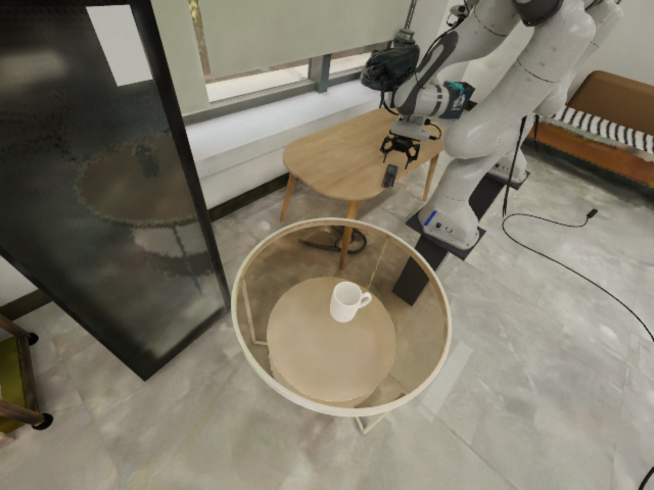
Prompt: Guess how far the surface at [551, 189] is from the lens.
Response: 218.1 cm

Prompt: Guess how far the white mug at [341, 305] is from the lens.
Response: 67.5 cm

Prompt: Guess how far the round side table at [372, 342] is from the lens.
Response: 71.6 cm

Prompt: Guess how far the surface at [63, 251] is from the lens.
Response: 56.0 cm

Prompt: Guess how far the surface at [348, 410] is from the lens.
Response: 60.3 cm

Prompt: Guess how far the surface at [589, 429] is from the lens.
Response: 106.1 cm

